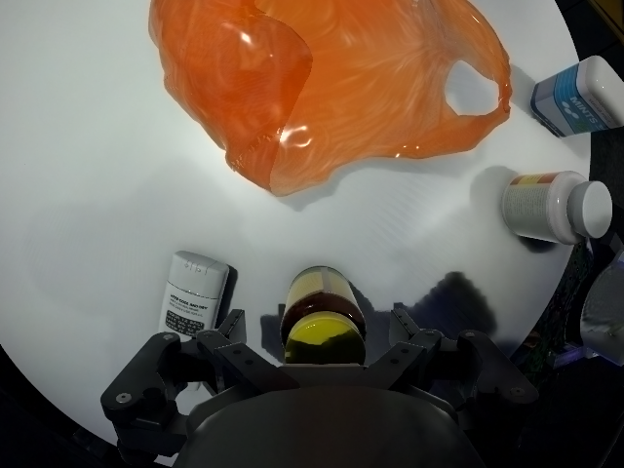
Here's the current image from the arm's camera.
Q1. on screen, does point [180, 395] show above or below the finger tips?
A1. below

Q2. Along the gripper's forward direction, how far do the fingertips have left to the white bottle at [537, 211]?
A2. 0.8 cm

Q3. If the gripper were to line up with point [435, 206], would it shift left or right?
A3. right

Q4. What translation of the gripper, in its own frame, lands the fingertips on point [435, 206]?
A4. 9.9 cm to the right / 6.9 cm up / 6.4 cm forward

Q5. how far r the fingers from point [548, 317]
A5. 40.8 cm

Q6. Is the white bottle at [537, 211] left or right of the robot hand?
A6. right

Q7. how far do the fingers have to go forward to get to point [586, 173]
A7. 6.4 cm

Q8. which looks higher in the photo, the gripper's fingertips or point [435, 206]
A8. point [435, 206]

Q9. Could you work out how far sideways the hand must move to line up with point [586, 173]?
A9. 29.6 cm to the right

